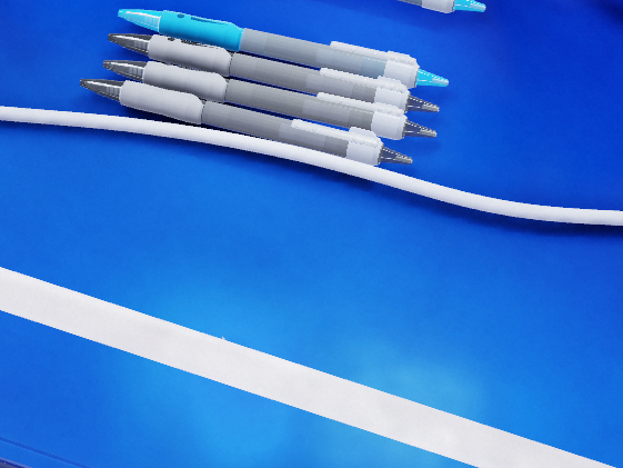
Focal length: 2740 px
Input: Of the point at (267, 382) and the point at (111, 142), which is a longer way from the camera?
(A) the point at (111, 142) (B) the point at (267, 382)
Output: (A) the point at (111, 142)
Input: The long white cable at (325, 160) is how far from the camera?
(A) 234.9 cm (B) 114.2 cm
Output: (B) 114.2 cm
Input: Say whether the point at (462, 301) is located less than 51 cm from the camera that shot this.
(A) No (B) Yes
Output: (A) No
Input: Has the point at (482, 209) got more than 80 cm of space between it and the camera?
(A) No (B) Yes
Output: (B) Yes
